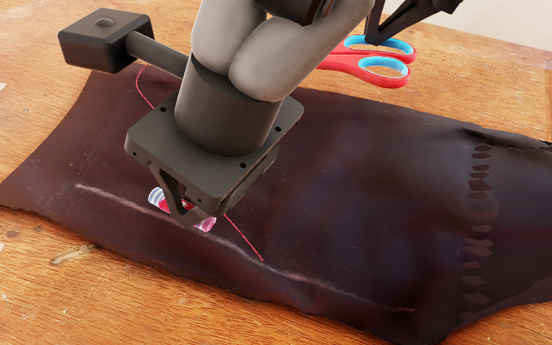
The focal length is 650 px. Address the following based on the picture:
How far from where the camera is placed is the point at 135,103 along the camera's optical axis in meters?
0.581

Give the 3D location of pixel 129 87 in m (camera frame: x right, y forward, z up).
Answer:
(-0.136, 0.601, 0.079)

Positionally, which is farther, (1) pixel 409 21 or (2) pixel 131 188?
(1) pixel 409 21

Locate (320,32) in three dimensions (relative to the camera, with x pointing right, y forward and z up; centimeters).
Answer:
(2.2, 32.2, 6.9)

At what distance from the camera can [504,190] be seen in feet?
1.825

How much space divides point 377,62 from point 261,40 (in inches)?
11.65

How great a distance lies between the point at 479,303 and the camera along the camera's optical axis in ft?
1.523

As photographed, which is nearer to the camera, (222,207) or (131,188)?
(222,207)

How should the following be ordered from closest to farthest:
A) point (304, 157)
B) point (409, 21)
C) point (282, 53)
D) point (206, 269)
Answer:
point (282, 53)
point (206, 269)
point (304, 157)
point (409, 21)

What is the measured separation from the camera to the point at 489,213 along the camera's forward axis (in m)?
0.533

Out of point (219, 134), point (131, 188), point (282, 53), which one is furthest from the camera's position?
point (131, 188)

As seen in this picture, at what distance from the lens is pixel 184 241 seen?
47.0cm

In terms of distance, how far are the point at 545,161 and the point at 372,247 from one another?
0.214 metres

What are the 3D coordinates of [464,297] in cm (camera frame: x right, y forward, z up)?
(13.6, 46.8, -9.0)

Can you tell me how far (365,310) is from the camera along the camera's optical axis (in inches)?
17.43

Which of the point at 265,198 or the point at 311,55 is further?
the point at 265,198

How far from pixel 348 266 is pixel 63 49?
241 mm

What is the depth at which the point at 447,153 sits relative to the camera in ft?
1.899

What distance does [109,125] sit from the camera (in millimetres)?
559

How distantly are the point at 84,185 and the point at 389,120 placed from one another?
278 mm

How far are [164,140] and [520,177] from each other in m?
0.347

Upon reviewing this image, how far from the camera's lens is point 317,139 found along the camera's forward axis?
571mm

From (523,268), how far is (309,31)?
11.08 inches
